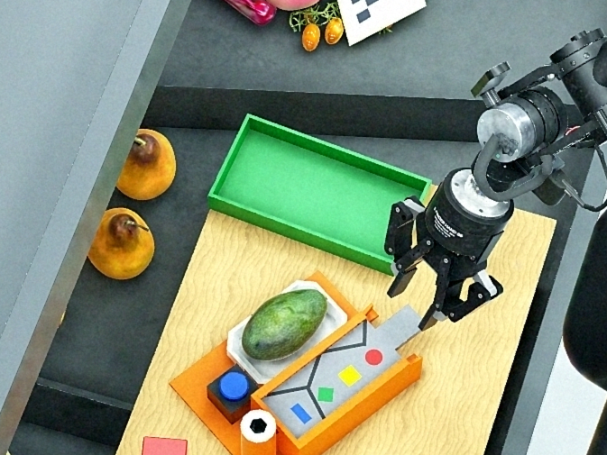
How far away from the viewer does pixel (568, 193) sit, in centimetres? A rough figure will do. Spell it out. two hundred forty-seven centimetres
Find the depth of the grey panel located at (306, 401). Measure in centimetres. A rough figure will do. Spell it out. two hundred fifty-five centimetres
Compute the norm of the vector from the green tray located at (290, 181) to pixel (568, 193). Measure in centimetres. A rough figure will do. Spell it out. thirty-seven centimetres
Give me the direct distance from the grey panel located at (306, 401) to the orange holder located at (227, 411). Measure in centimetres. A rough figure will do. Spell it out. eight centimetres
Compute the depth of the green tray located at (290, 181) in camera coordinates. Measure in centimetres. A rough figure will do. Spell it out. two hundred seventy-two centimetres
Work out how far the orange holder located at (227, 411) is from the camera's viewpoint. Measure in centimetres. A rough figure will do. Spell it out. two hundred fifty-eight centimetres
